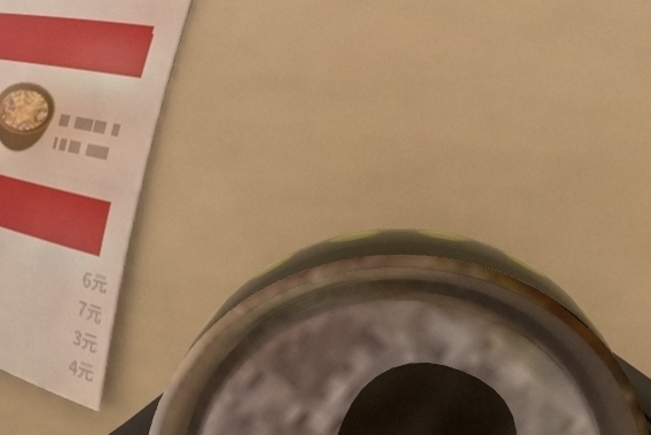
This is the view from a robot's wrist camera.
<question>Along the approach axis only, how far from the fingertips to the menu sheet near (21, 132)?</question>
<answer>about 99 millimeters</answer>
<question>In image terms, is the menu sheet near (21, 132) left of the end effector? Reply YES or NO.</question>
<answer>YES</answer>
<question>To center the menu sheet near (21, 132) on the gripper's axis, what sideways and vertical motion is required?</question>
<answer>left: 133 millimeters, up: 12 millimeters</answer>
